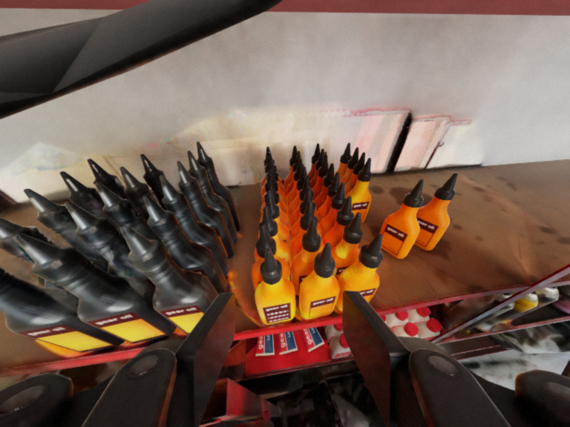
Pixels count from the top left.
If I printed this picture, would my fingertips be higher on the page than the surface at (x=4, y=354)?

Yes.

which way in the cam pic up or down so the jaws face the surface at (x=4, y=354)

Down, toward the surface at (x=4, y=354).

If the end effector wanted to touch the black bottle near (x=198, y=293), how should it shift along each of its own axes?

Measured from the fingertips in the gripper frame, the black bottle near (x=198, y=293) lies 0.099 m to the left, 0.046 m down and 0.107 m forward.

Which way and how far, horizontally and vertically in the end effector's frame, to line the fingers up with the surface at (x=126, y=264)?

The sideways and vertical offset from the gripper's axis to the surface at (x=126, y=264) is 0.189 m to the left and 0.016 m down.

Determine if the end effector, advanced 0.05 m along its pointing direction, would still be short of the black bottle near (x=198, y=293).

yes

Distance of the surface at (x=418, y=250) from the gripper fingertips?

0.391 m, roughly.

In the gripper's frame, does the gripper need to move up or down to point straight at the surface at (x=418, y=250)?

In the gripper's own frame, the vertical direction toward the surface at (x=418, y=250) is down.

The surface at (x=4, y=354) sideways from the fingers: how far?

0.385 m to the left, more or less.

